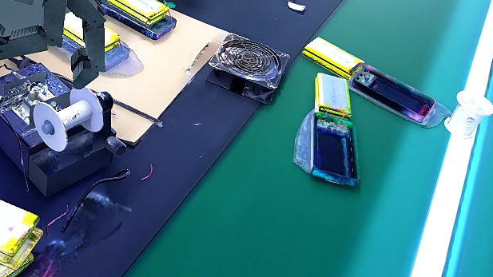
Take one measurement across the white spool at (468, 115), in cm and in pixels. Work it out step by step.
Physical size ≈ 8.8 cm
Edges: (458, 136), (480, 94)
Size in the image = √((480 - 458)² + (136 - 94)²) = 47 px
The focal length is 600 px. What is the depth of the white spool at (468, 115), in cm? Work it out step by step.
Distance from the camera = focal length × physical size / size in the image = 600 × 8.8 / 47 = 112.3 cm
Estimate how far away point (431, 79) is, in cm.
126.5
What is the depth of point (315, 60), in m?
1.222
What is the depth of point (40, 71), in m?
0.931
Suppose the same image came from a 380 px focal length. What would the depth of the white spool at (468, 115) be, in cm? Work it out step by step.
Distance from the camera = focal length × physical size / size in the image = 380 × 8.8 / 47 = 71.1 cm
